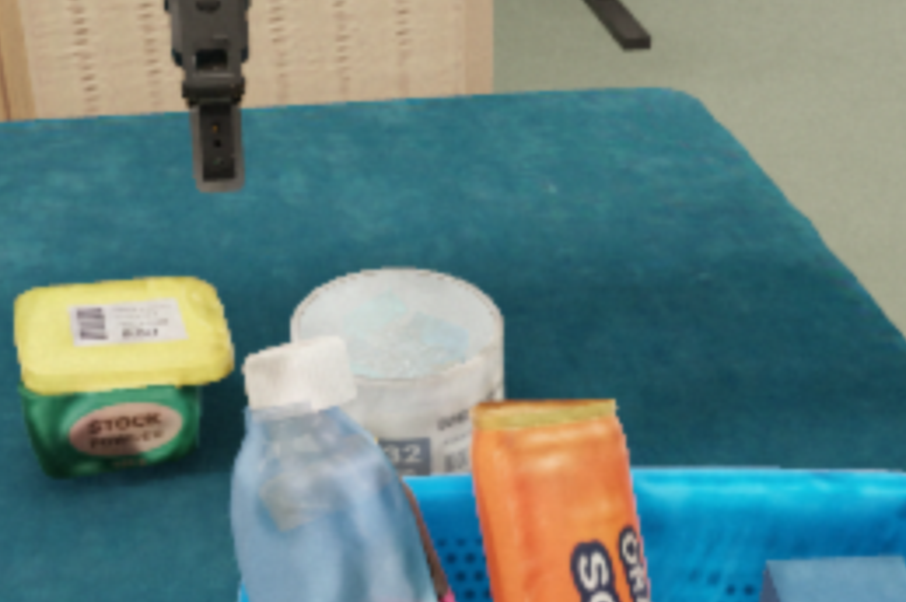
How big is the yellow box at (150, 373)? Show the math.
Real size ≈ 9.5 cm
Edges: (17, 385), (233, 367)
Size in the image = √((233 - 17)² + (385 - 367)²) = 217 px
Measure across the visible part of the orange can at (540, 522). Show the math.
Real size ≈ 5.2 cm
Edges: (483, 532), (635, 507)
Size in the image = √((635 - 483)² + (532 - 507)²) = 154 px
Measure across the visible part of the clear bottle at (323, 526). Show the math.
Real size ≈ 5.3 cm
Edges: (234, 549), (408, 505)
Size in the image = √((408 - 234)² + (549 - 505)²) = 179 px
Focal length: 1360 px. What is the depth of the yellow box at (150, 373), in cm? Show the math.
Distance from the camera = focal length · real size / size in the image = 1360 · 9.5 / 217 = 59.5 cm
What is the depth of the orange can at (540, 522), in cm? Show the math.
Distance from the camera = focal length · real size / size in the image = 1360 · 5.2 / 154 = 45.9 cm
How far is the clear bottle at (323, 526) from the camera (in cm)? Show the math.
Distance from the camera = focal length · real size / size in the image = 1360 · 5.3 / 179 = 40.3 cm
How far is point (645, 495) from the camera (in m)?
0.50
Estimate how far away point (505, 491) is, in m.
0.45
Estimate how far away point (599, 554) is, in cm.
44.3
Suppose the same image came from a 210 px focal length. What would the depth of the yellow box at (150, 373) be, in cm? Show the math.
Distance from the camera = focal length · real size / size in the image = 210 · 9.5 / 217 = 9.2 cm
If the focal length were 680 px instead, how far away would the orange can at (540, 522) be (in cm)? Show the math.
Distance from the camera = focal length · real size / size in the image = 680 · 5.2 / 154 = 23.0 cm
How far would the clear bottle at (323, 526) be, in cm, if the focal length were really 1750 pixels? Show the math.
Distance from the camera = focal length · real size / size in the image = 1750 · 5.3 / 179 = 51.8 cm
